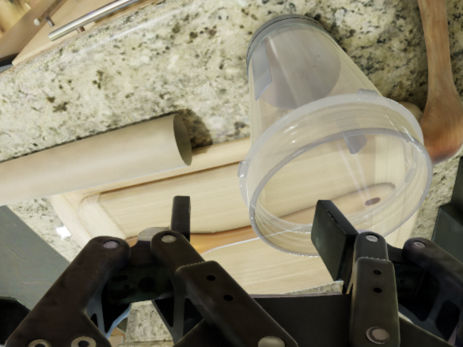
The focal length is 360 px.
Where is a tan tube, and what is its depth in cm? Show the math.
Position in the image: (106, 160)
Endpoints: (66, 143), (76, 190)
Apparent size = √((76 - 66)² + (190 - 143)²) = 48 px
True size ≈ 4.6 cm
Distance = focal length × true size / apparent size = 360 × 4.6 / 48 = 34.5 cm
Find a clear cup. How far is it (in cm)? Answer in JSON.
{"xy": [378, 175], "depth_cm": 20.2}
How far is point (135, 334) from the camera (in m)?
0.58
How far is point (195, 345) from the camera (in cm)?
7.2
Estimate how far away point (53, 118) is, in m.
0.34
